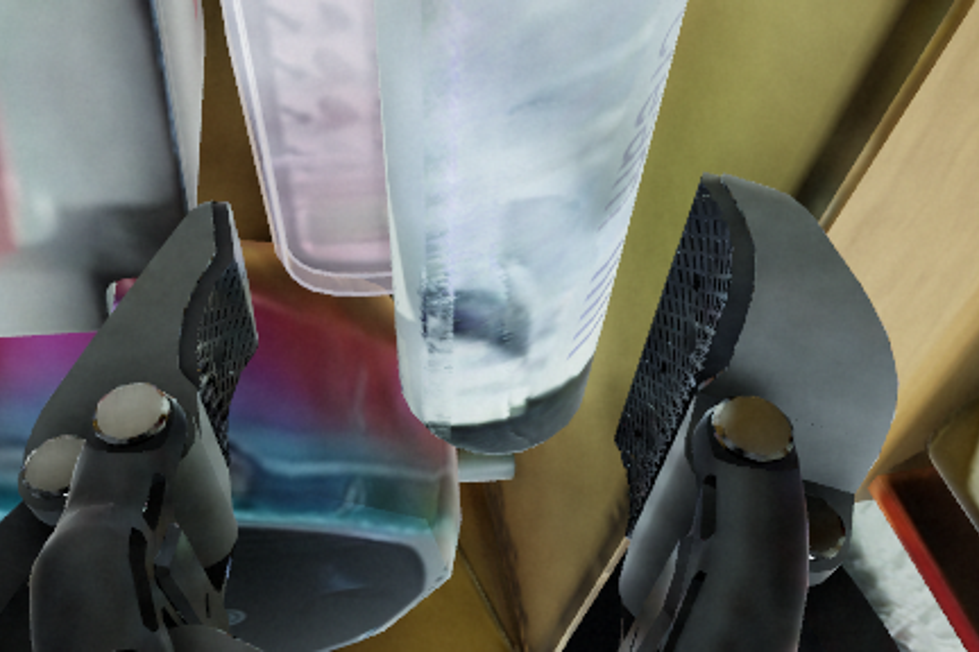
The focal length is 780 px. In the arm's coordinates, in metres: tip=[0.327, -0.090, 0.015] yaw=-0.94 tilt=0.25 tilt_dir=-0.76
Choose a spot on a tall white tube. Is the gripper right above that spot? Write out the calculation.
Tall white tube: pixel (511, 150)
Going straight down, the gripper lands at: (442, 172)
Error right in the image ~ 0.010 m
Error up in the image ~ 0.008 m
Image right, in the arm's axes = (cos(yaw), sin(yaw)) = (cos(-0.94), sin(-0.94)) = (0.590, -0.808)
Image up, in the arm's axes = (-sin(yaw), cos(yaw)) = (0.808, 0.590)
Move = error right * image right + error up * image up = 0.010 * (0.590, -0.808) + 0.008 * (0.808, 0.590) = (0.012, -0.003) m
Goal = tip + move = (0.327, -0.090) + (0.012, -0.003) = (0.339, -0.093) m
Length of the move = sqrt(0.012**2 + (-0.003)**2) = 0.012 m
Lined up (within 0.02 m)? 0.012 < 0.02, so yes
